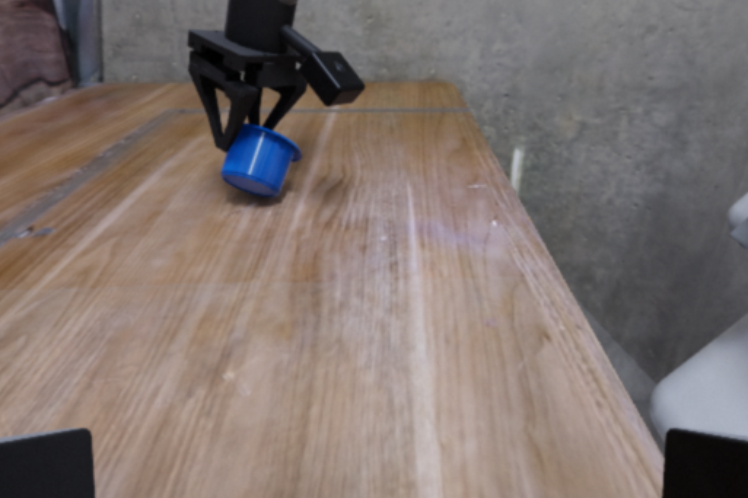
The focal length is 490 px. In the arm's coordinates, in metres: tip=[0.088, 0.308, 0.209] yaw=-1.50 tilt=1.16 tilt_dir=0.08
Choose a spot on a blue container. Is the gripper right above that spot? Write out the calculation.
Blue container: pixel (264, 157)
Spot straight below the gripper: below the image
Offset right in the image: about -0.107 m
Offset up in the image: about 0.387 m
Image right, in the arm's axes = (cos(yaw), sin(yaw)) = (cos(-1.50), sin(-1.50)) = (0.071, -0.997)
Image up, in the arm's axes = (-sin(yaw), cos(yaw)) = (0.997, 0.071)
Move = offset right * image right + offset up * image up = -0.107 * (0.071, -0.997) + 0.387 * (0.997, 0.071) = (0.378, 0.134) m
Goal = tip + move = (0.088, 0.308) + (0.378, 0.134) = (0.466, 0.442) m
Distance to move = sqrt(0.378^2 + 0.134^2) = 0.401 m
Lined up (within 0.02 m)? 0.401 >= 0.02, so no
